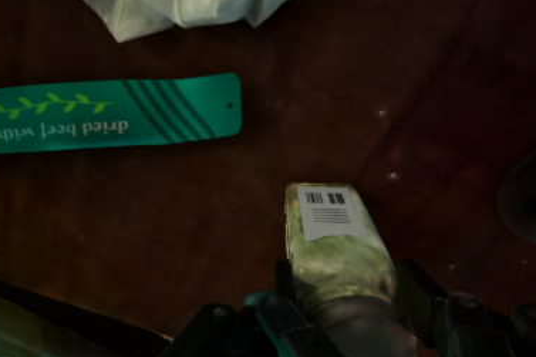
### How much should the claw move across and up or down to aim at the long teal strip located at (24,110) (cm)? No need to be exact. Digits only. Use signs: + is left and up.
[17, 8]

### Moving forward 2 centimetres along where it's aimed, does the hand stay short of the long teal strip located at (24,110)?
Yes.

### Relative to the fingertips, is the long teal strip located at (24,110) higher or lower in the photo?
Higher.

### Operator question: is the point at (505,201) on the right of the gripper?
Yes.

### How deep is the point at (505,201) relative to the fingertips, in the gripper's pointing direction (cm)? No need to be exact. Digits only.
5

